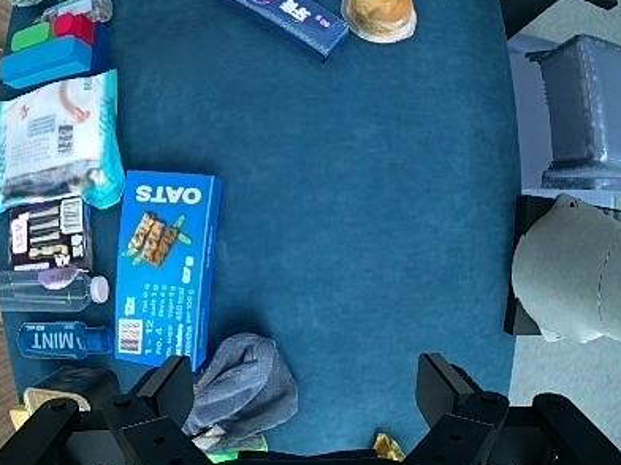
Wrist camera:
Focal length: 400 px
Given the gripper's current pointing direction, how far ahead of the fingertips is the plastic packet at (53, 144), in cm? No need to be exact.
about 24 centimetres
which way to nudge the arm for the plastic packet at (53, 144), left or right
left
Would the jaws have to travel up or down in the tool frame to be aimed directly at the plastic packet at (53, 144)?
up
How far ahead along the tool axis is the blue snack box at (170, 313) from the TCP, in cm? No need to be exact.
about 26 centimetres
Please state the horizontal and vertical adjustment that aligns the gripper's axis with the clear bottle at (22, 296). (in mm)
332 millimetres to the left, then 33 millimetres down
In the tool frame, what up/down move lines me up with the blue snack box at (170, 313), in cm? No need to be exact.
5 centimetres down
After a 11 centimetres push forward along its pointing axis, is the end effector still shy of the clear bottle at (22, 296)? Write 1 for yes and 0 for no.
1
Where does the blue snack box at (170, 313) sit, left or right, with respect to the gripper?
left
